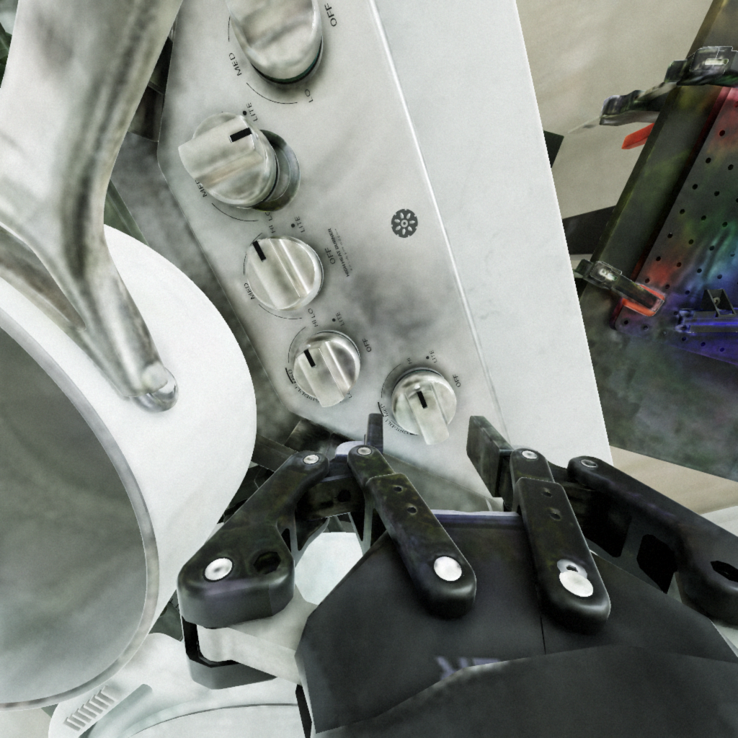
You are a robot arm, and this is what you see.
Let me know the depth of the stove knob near (x=270, y=274). Answer: 174 mm
What's the distance to the point at (x=322, y=191) from the camera position? Answer: 199 mm
How far does the camera sit from the point at (x=639, y=340)? Answer: 423 mm
What distance separates the point at (x=651, y=594) from the camera? Answer: 71 mm
Is the point at (x=476, y=3) nearer to the camera than the point at (x=631, y=1), or the other way round? Answer: the point at (x=476, y=3)
Please tell me the depth of the point at (x=545, y=83) as seen from the camera. Answer: 938 mm
Please compute the straight-line distance between the stove knob near (x=270, y=274) and the point at (x=322, y=191). Answer: 66 mm
Please tell me the depth of the point at (x=604, y=47) as seen from the camera. Answer: 906 mm
